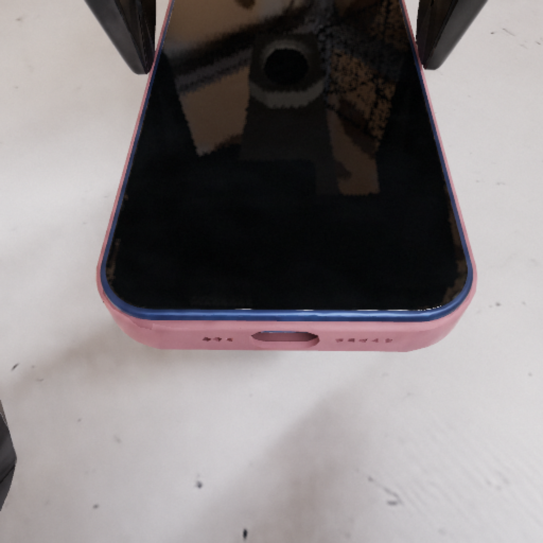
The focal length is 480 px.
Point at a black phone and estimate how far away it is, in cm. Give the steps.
Position in the image: (344, 162)
Edge pixels: (128, 161), (444, 161)
Size in pixels = 444 − 128 = 316 px
True size ≈ 7.1 cm
Distance = focal length × true size ÷ size in pixels = 480 × 7.1 ÷ 316 = 10.8 cm
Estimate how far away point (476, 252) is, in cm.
19.4
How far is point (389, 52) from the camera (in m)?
0.131
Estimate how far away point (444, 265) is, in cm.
9.1
